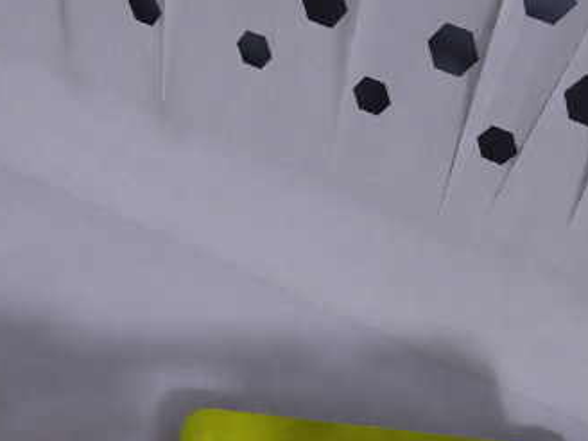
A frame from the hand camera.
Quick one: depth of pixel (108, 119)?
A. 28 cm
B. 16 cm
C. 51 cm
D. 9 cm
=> B
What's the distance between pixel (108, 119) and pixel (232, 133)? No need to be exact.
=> 2 cm
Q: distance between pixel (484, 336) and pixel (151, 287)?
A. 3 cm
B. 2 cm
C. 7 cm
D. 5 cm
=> D
